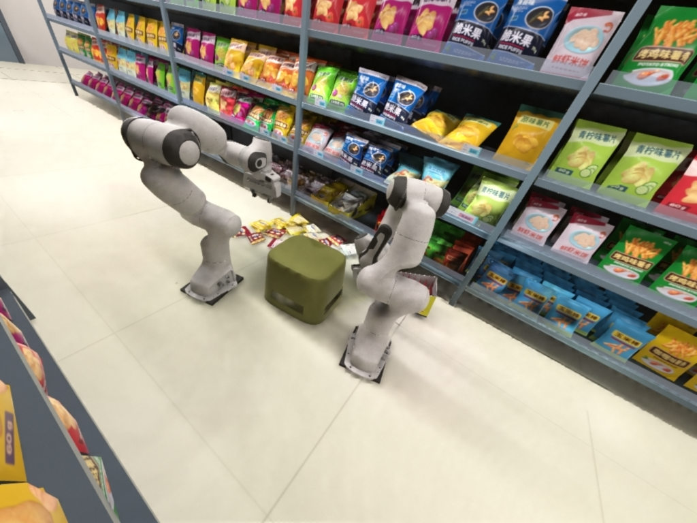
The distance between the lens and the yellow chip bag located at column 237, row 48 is 1561 mm.
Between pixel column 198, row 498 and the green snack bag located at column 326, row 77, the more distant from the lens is the green snack bag located at column 326, row 77.
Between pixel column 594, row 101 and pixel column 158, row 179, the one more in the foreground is pixel column 158, row 179.
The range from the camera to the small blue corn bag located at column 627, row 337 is 1039 mm.
